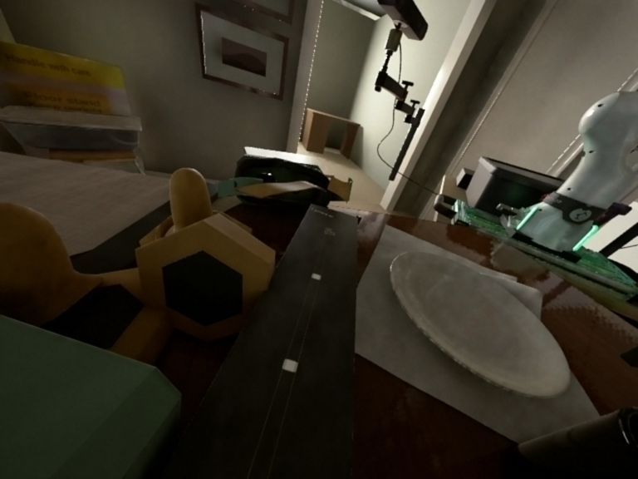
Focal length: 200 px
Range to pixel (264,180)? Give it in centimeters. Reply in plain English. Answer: Along the camera's viewing axis, pixel (264,180) is 39.1 cm out.
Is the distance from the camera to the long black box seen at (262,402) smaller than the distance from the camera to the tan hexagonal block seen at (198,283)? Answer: yep
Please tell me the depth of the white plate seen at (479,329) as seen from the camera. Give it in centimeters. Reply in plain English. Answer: Relative to the camera, the white plate seen at (479,329) sits at a depth of 26.3 cm.
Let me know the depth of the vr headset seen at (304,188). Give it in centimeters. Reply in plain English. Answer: From the viewpoint of this photo, the vr headset seen at (304,188) is 29.9 cm away.
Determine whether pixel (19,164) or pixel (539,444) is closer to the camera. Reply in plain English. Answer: Comparing pixel (19,164) and pixel (539,444), the smaller distance from the camera belongs to pixel (539,444).
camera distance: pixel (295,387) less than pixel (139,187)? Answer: yep
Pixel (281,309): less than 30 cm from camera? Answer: yep
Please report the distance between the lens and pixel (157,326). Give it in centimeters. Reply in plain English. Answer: Measured from the camera, pixel (157,326) is 16.5 cm away.
